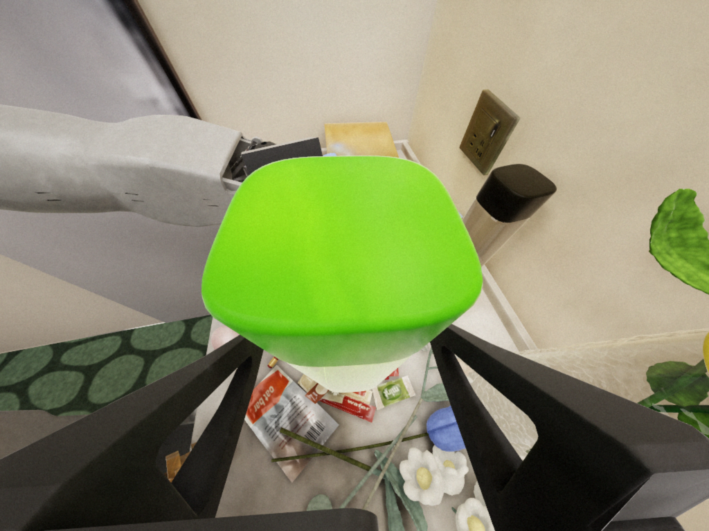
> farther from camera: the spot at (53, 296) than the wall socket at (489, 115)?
Yep.
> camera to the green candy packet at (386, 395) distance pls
285 millimetres.
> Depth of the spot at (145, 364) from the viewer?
1107 millimetres.
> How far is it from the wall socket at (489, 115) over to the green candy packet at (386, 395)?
437 millimetres.
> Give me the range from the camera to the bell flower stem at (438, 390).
268 millimetres.
